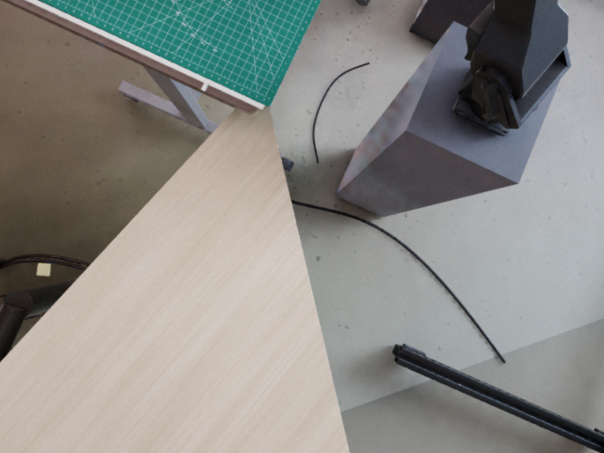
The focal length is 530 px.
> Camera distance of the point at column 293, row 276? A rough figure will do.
0.7 m
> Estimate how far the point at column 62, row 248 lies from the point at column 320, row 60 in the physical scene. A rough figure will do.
0.8 m
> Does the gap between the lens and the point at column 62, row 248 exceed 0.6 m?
Yes
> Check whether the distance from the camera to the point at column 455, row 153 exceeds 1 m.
No
